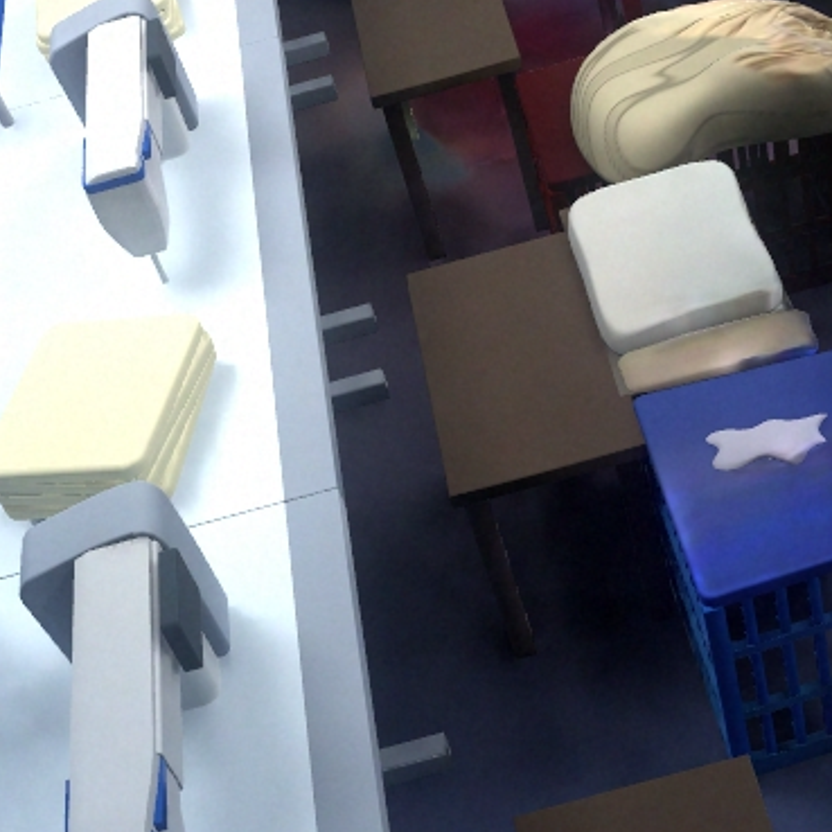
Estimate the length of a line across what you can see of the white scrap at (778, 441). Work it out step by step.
Real size ≈ 16.0 cm
Endpoints: (717, 448), (824, 437)
Size in pixels = √((824 − 717)² + (448 − 437)²) = 108 px
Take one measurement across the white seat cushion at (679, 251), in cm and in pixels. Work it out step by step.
Real size ≈ 29.6 cm
Endpoints: (584, 280), (755, 230)
Size in pixels = √((755 − 584)² + (280 − 230)²) = 178 px
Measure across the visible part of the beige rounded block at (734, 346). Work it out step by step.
Real size ≈ 30.7 cm
Endpoints: (622, 373), (811, 329)
Size in pixels = √((811 − 622)² + (373 − 329)²) = 194 px
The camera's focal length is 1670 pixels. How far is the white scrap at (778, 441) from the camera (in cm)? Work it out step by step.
Distance = focal length × real size / size in pixels = 1670 × 16.0 / 108 = 247.4 cm
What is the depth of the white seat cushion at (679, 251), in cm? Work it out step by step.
Distance = focal length × real size / size in pixels = 1670 × 29.6 / 178 = 277.7 cm
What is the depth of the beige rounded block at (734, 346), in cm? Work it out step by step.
Distance = focal length × real size / size in pixels = 1670 × 30.7 / 194 = 264.3 cm
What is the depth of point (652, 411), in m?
2.589
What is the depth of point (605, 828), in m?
2.109
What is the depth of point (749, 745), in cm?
268.9
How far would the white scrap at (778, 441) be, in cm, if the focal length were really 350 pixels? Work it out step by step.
Distance = focal length × real size / size in pixels = 350 × 16.0 / 108 = 51.9 cm
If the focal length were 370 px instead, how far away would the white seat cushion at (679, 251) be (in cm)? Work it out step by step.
Distance = focal length × real size / size in pixels = 370 × 29.6 / 178 = 61.5 cm
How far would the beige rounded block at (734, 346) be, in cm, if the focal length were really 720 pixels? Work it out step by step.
Distance = focal length × real size / size in pixels = 720 × 30.7 / 194 = 113.9 cm
